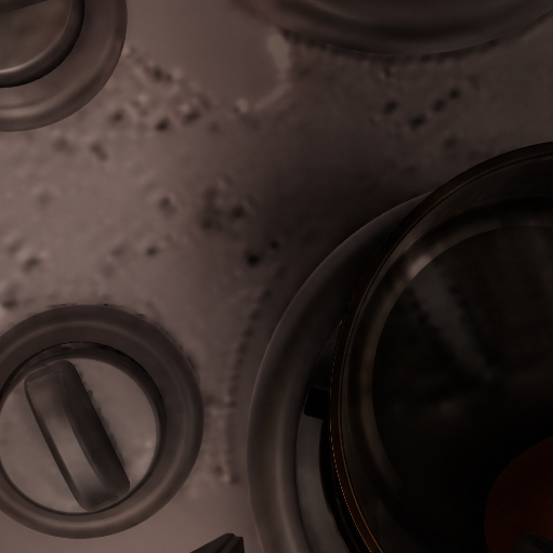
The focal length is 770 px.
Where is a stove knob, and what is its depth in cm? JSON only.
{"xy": [103, 424], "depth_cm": 16.8}
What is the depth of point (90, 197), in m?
0.18
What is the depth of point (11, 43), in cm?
16.3
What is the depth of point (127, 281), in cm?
17.9
